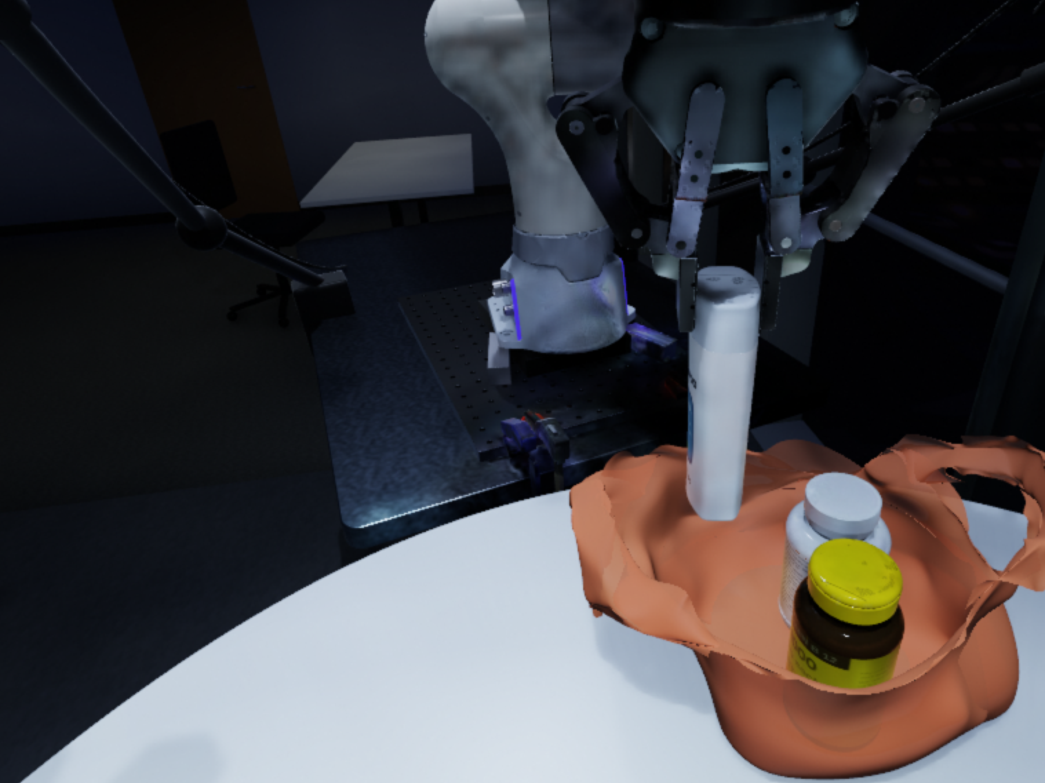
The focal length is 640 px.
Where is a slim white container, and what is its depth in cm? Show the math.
Pixel: (713, 465)
Opposite edges: (688, 425), (748, 431)
Size in pixels = √((748 − 688)² + (431 − 425)²) = 60 px
True size ≈ 2.9 cm
Distance from the camera = focal length × true size ÷ size in pixels = 640 × 2.9 ÷ 60 = 30.9 cm
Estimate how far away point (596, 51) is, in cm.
62.9
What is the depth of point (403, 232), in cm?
138.3
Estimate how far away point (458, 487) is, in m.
0.628
